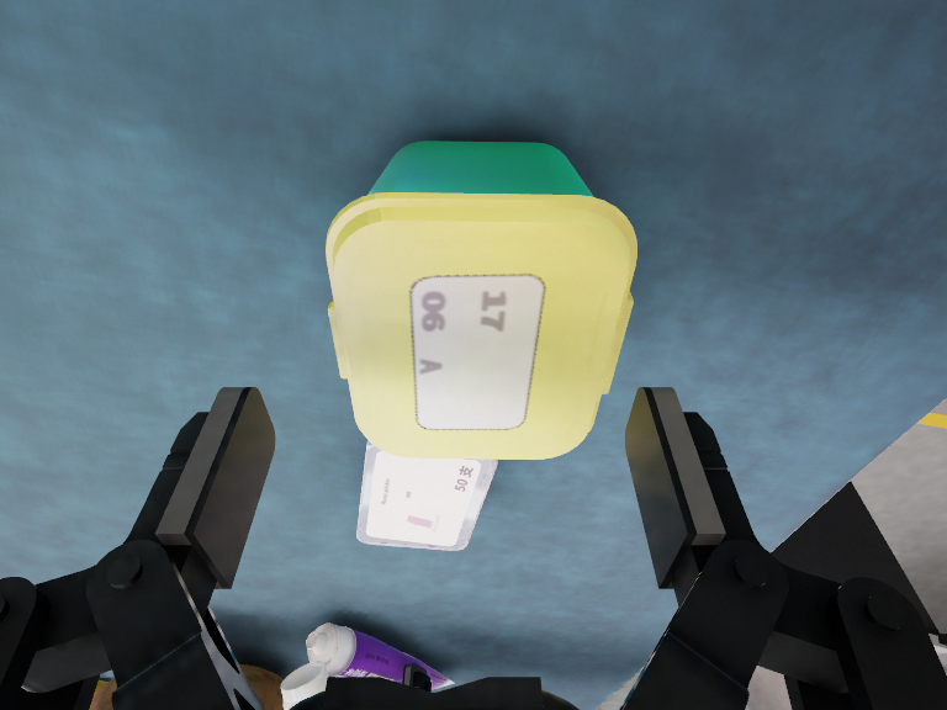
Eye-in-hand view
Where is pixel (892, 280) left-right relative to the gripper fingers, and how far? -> 16.6cm right
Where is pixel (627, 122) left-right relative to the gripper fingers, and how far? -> 5.4cm right
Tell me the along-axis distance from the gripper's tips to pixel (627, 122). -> 8.5cm
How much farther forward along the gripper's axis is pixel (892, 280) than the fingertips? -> 8.3cm
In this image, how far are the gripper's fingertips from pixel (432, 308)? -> 2.2cm
